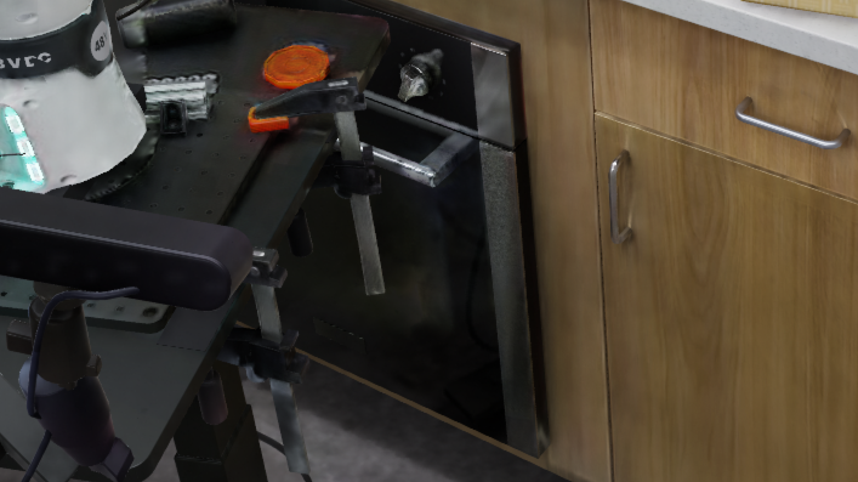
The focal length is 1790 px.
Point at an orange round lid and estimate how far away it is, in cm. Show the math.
Pixel: (282, 62)
Edge pixels: (264, 76), (327, 56)
Size in the image = √((327 - 264)² + (76 - 56)²) = 66 px
True size ≈ 6.3 cm
Depth = focal length · true size / size in the image = 1790 · 6.3 / 66 = 170.9 cm
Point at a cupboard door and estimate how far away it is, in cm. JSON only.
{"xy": [845, 318], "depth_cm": 176.6}
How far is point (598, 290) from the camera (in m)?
1.960
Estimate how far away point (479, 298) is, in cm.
203.9
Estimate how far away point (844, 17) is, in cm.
158.8
